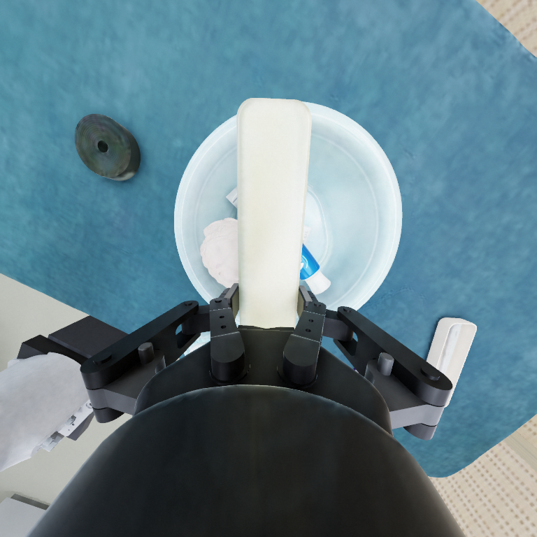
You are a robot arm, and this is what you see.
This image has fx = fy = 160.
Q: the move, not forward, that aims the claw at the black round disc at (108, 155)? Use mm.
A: 234 mm to the left and 163 mm up
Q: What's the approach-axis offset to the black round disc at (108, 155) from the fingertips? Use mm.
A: 117 mm
